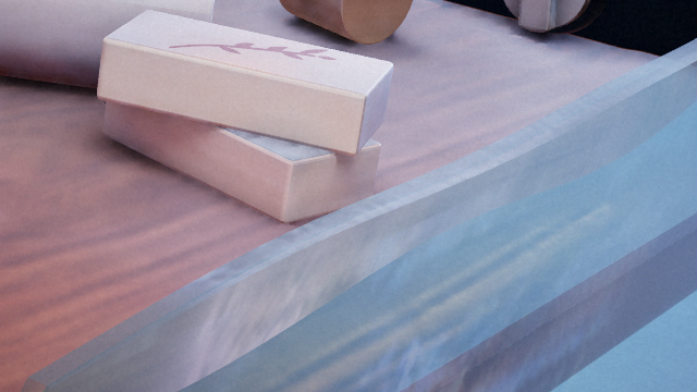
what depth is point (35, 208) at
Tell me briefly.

It's roughly 40.1 cm from the lens.

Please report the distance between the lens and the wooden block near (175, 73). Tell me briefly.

42.0 cm, roughly.

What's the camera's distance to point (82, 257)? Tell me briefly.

That's 38.0 cm.

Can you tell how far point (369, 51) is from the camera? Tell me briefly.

Depth: 55.2 cm.

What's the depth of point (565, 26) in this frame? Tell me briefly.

59.9 cm or so.

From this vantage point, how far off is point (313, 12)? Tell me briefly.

Estimated at 55.7 cm.

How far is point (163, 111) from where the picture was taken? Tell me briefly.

Point (163, 111) sits about 42.3 cm away.

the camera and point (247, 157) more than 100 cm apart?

no

